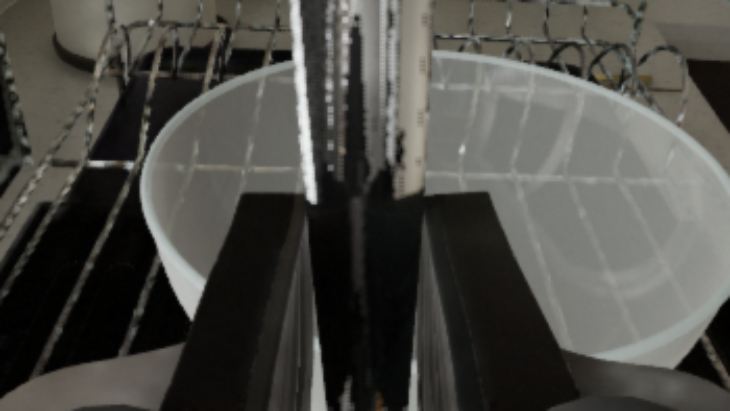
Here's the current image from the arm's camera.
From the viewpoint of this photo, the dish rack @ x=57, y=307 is 12.2 inches away.
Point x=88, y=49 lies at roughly 24.4 inches from the camera.
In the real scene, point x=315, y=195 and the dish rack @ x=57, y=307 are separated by 10.6 inches, point to point.
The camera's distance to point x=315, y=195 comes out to 2.8 inches.
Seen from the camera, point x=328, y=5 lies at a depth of 2.6 inches.
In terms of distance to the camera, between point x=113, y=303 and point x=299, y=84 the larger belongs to point x=113, y=303.
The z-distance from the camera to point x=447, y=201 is 2.9 inches.
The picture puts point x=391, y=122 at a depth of 2.7 inches.
